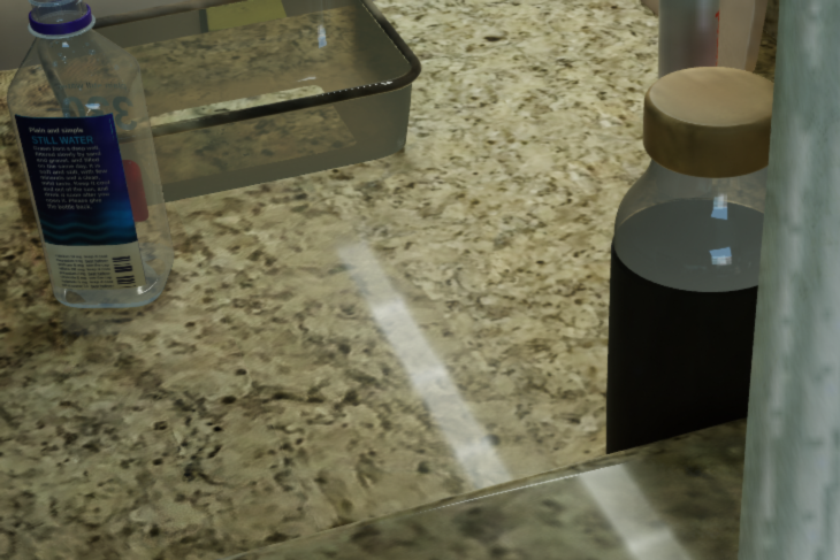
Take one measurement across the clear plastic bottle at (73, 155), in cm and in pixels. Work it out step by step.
Actual span: about 6.9 cm
Opposite edges: (22, 165), (153, 140)
Apparent span = sqrt((153 - 22)^2 + (165 - 140)^2) = 133 px
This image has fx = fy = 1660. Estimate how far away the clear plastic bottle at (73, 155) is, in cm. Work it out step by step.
Depth = focal length * actual span / apparent span = 1660 * 6.9 / 133 = 86.1 cm
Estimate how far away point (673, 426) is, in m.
0.667
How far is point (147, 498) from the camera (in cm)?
77.8
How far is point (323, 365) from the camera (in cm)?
86.0
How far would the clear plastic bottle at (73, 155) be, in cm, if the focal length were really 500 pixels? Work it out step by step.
Depth = focal length * actual span / apparent span = 500 * 6.9 / 133 = 25.9 cm
